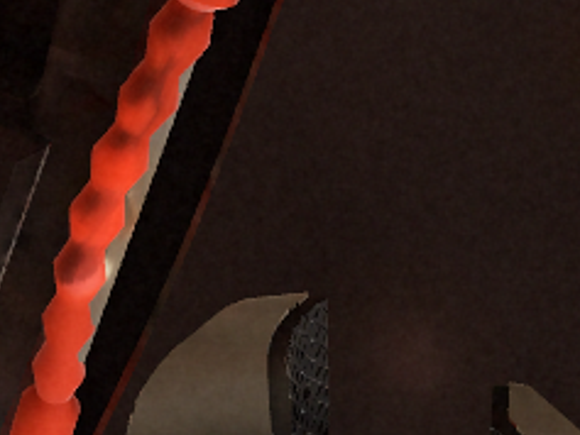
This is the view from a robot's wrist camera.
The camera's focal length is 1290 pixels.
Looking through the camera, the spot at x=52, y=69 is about 0.227 m away.
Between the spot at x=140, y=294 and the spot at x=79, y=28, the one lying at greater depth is the spot at x=140, y=294.
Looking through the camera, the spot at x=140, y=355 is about 0.254 m away.
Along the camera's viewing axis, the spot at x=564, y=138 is 0.213 m out.
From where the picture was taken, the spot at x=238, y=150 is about 0.227 m away.
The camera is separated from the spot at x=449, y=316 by 0.235 m.
